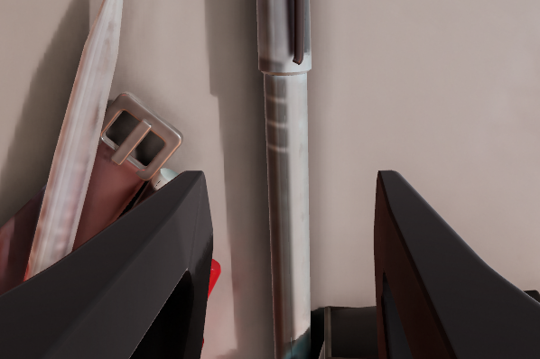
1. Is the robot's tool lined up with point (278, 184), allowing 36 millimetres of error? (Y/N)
Y
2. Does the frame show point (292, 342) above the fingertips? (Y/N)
N.
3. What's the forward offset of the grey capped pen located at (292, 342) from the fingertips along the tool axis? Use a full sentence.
The forward distance from the fingertips along the gripper's pointing direction to the grey capped pen located at (292, 342) is 19 millimetres.
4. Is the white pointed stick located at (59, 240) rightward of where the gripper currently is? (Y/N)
N
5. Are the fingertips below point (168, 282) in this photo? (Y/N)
N.
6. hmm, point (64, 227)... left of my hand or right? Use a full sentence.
From the hand's current position, point (64, 227) is to the left.
